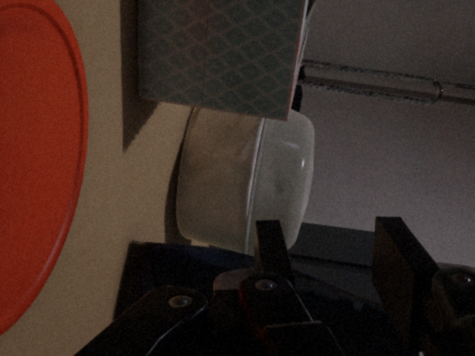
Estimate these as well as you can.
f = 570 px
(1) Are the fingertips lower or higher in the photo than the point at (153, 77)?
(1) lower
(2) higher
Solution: (1)
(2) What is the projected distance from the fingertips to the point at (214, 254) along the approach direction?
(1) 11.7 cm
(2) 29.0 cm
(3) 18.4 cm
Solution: (2)
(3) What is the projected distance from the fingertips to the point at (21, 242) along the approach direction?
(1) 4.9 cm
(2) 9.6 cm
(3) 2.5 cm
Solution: (2)
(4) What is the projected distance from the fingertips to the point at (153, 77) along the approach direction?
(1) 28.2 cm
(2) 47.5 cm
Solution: (1)
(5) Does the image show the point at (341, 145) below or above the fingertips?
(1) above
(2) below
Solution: (1)
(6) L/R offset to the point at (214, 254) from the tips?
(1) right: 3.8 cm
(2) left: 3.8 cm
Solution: (2)
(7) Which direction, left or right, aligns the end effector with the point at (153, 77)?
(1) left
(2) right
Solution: (1)
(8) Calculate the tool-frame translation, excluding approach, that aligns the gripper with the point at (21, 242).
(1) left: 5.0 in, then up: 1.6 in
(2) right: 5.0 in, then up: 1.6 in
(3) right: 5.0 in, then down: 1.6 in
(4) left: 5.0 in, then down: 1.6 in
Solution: (4)
